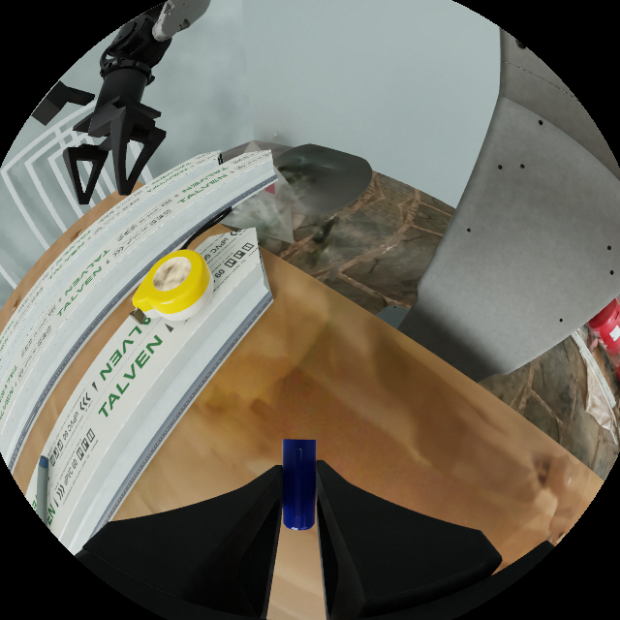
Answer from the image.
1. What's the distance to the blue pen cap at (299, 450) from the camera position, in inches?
That's 3.2 inches.
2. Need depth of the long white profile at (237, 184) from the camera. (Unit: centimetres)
I'd say 33.5 centimetres.
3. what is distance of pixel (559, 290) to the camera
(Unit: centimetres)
About 12.8 centimetres from the camera.
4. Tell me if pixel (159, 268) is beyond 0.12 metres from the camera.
yes
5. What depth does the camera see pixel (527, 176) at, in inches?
The depth is 4.3 inches.
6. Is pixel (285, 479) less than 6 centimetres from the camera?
no
